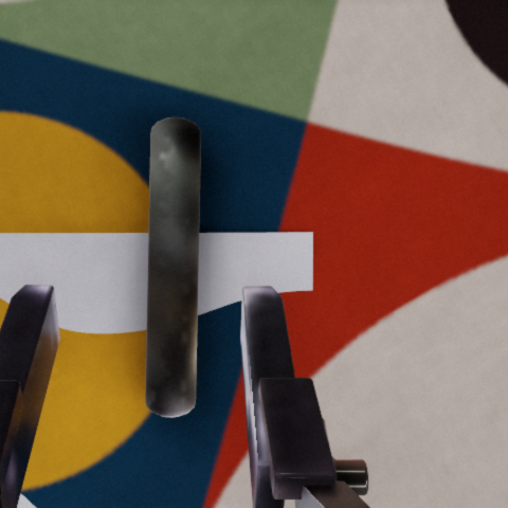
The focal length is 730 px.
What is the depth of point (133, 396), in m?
0.24
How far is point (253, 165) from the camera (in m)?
0.23
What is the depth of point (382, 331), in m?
0.23
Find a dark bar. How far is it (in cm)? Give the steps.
Pixel: (170, 373)
Edge pixels: (170, 416), (176, 117)
Size in pixels = sqrt((176 - 170)^2 + (416 - 117)^2) = 299 px
Real size: about 8.8 cm
Distance from the camera = focal length * real size / size in pixels = 730 * 8.8 / 299 = 21.5 cm
